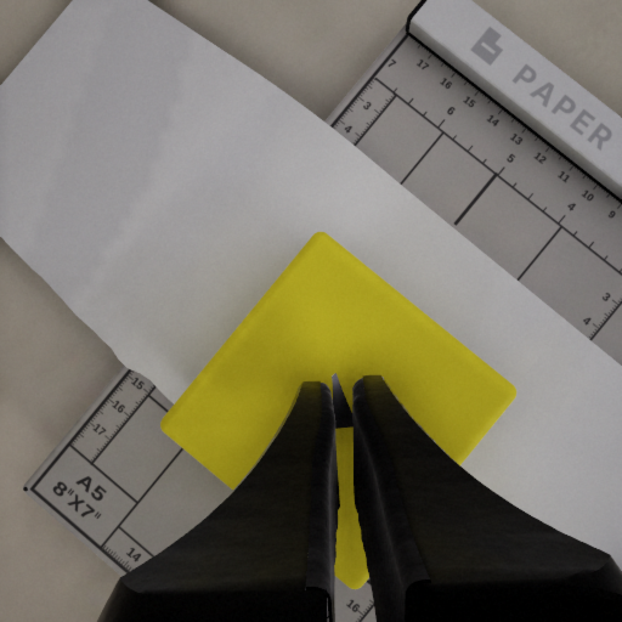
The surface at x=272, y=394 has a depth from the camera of 14.5 cm.
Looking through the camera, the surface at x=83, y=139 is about 23.3 cm away.
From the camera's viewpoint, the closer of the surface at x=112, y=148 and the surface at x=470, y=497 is the surface at x=470, y=497.
